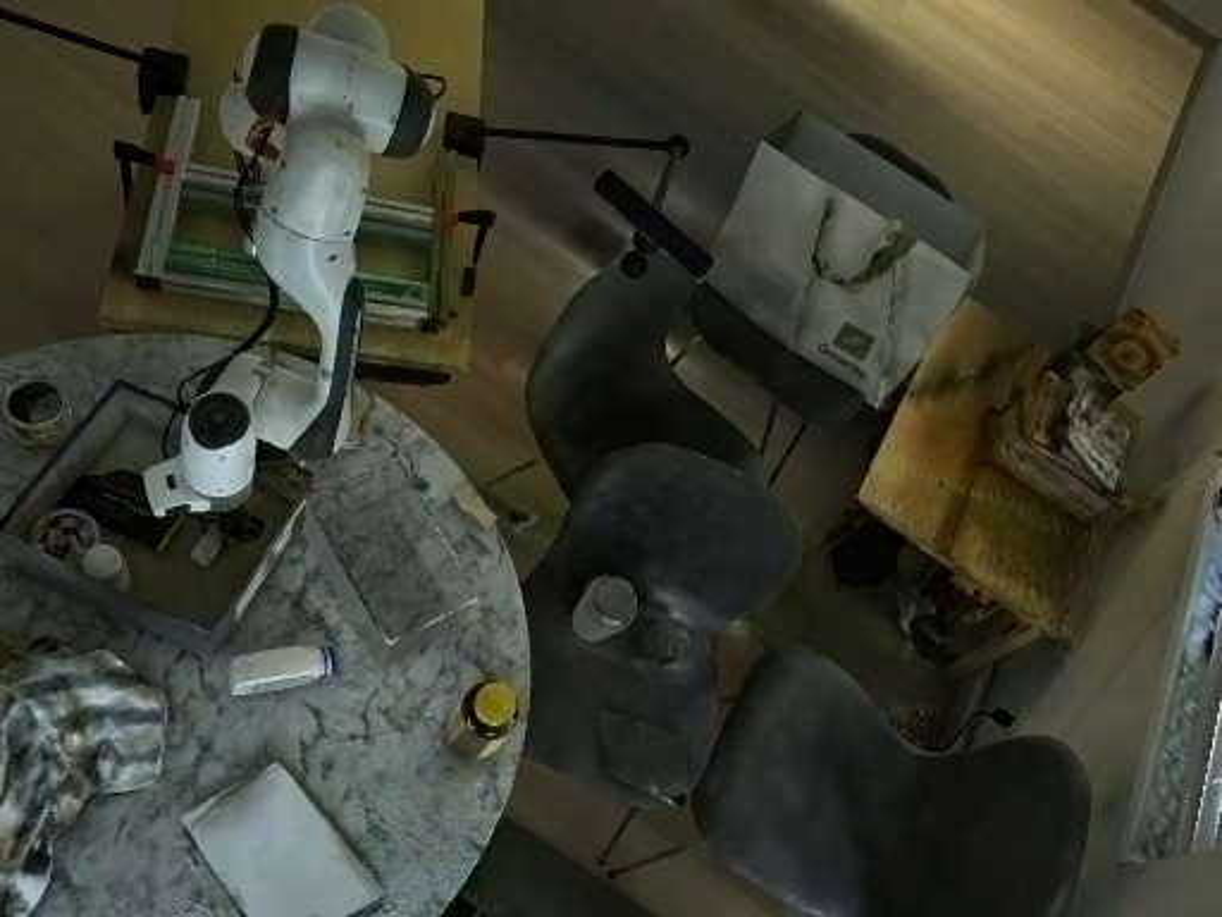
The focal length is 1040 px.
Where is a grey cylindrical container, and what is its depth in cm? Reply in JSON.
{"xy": [602, 598], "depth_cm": 197.3}
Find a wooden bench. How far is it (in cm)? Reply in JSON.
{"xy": [977, 526], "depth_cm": 236.7}
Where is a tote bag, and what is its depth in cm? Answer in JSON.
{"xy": [874, 280], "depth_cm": 222.9}
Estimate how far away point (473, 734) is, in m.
1.388
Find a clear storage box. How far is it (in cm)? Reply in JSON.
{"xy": [352, 533], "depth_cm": 159.2}
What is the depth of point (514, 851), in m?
2.160
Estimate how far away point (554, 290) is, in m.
2.912
